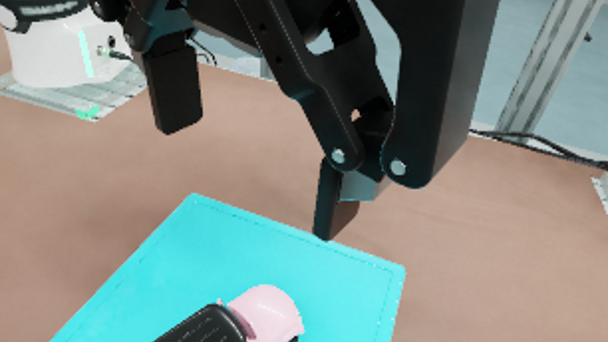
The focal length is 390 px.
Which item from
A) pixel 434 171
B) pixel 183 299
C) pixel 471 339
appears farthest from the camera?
pixel 471 339

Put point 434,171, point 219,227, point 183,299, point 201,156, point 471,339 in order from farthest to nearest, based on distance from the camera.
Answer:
point 201,156
point 471,339
point 219,227
point 183,299
point 434,171

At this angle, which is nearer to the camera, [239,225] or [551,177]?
[239,225]

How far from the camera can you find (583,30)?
28.42 inches

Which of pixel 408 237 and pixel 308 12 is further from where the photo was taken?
pixel 408 237

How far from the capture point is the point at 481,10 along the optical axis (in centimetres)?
7.7

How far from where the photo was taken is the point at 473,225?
21.14 inches

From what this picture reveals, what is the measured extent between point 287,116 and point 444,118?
644 mm

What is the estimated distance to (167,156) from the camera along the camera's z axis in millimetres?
612

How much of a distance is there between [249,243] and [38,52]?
1.690 ft

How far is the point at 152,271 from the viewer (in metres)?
0.34

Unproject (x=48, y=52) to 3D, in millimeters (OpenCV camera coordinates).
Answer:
(-393, -186, 640)

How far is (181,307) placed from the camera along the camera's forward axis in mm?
316

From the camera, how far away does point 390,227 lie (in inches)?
20.76

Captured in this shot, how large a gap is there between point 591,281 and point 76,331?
1.864ft

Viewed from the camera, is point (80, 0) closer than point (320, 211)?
No

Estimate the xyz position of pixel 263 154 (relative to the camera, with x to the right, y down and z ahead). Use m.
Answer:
(-0.061, -0.028, 0.630)

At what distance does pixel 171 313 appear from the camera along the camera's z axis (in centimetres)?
31.2

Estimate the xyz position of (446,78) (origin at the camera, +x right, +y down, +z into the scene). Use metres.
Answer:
(0.030, -0.019, 0.077)

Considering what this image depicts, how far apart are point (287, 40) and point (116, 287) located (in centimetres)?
29.8

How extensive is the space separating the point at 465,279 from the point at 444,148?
1.441 ft

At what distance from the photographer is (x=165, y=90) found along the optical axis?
0.558 feet

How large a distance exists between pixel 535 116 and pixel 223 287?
2.757 ft
